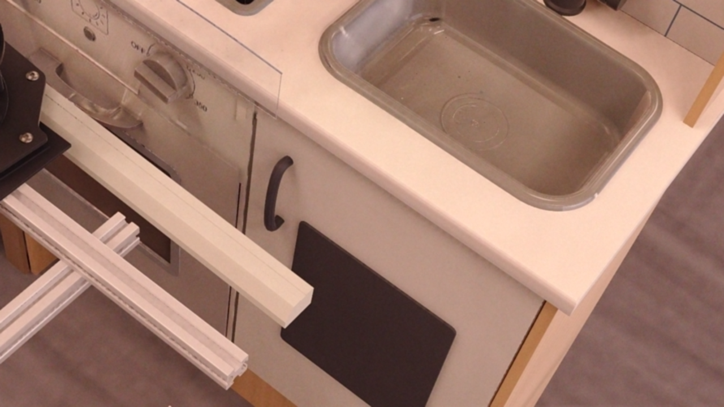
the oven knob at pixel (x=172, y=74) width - 40 millimetres
